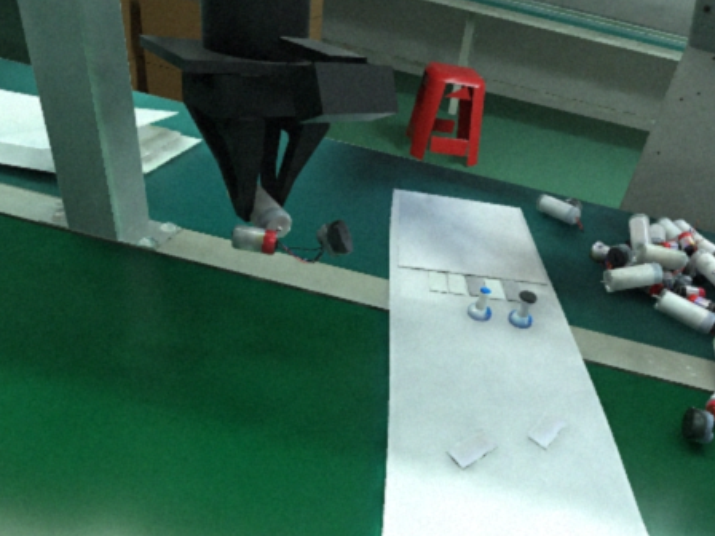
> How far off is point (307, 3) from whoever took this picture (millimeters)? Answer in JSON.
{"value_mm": 294}
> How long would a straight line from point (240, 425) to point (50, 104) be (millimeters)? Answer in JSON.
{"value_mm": 266}
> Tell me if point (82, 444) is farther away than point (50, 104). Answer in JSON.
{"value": false}
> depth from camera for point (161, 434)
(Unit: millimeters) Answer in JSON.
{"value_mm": 311}
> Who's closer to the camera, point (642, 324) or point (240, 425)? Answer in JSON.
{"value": "point (240, 425)"}
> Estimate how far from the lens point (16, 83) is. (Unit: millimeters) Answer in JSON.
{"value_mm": 729}
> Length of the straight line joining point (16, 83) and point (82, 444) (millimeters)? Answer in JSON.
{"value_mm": 595}
